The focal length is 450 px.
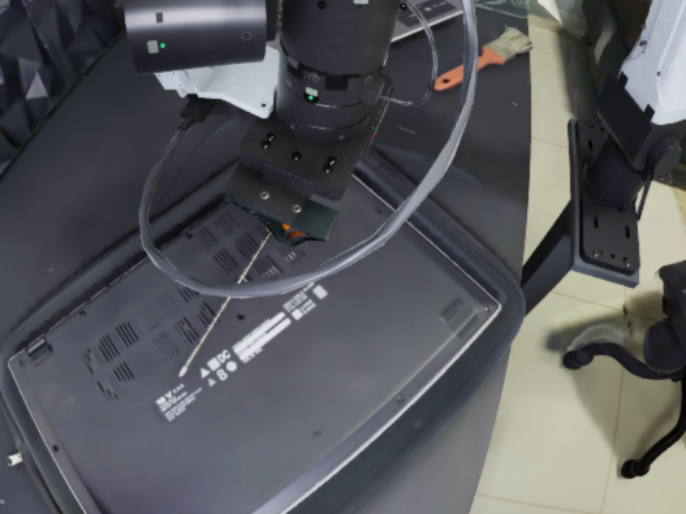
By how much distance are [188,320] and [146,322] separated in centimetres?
3.6

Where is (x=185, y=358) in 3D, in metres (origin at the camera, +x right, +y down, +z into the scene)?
(-0.120, 0.080, 0.330)

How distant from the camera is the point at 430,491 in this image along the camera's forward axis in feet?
1.037

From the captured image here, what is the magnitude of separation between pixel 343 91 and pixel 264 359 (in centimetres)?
20.7

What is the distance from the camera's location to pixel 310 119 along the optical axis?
0.770 feet

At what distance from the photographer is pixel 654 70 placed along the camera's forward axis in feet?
0.901

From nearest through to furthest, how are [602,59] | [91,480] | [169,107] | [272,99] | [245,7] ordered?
[245,7], [272,99], [91,480], [169,107], [602,59]

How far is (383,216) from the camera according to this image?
0.396 meters

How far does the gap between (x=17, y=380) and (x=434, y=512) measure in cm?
35.9

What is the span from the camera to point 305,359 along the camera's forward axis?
1.098 ft

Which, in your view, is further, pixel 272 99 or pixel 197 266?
pixel 197 266

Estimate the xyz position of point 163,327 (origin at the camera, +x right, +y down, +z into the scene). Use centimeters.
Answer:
(-14.2, 5.8, 34.0)

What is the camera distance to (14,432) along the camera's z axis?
0.300 m

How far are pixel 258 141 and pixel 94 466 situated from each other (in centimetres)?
27.0

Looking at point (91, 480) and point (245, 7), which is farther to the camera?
point (91, 480)

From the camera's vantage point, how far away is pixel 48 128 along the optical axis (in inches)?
19.09

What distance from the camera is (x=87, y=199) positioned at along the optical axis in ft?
1.418
